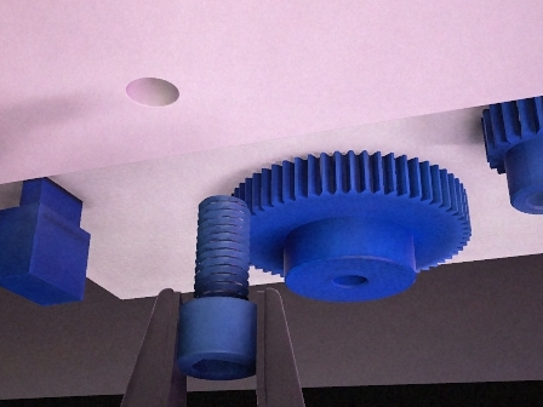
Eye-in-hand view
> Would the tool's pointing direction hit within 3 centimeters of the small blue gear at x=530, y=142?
No
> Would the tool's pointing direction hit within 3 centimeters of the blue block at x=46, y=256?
No
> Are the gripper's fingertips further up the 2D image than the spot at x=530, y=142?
No.
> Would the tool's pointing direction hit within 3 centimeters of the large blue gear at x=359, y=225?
No
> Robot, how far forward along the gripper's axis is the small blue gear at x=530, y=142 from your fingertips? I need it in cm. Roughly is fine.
5 centimeters forward.
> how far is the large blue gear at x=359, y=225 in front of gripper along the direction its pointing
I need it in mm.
57 millimeters ahead.
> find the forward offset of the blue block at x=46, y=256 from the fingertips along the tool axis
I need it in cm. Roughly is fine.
About 5 centimeters along the axis.
